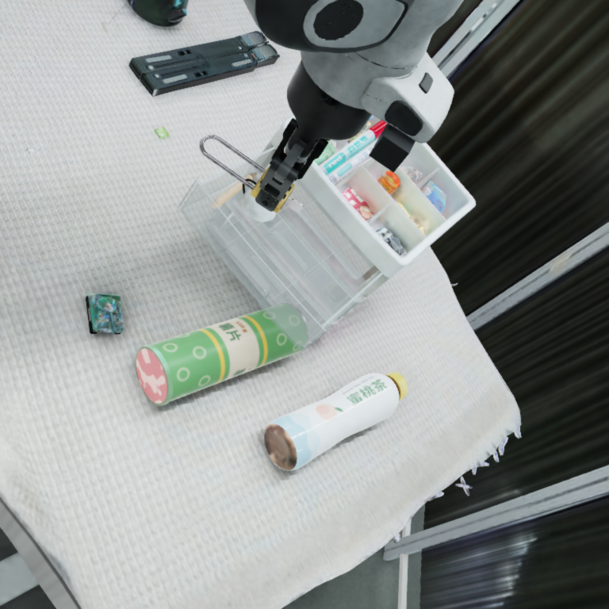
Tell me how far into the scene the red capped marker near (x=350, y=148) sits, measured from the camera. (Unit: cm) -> 80.3
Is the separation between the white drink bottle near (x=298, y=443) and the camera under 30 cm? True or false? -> false
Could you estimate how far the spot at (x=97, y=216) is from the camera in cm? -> 84.1
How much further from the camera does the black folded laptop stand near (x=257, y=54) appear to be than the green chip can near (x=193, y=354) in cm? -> 38.7
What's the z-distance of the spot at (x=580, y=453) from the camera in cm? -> 129.2
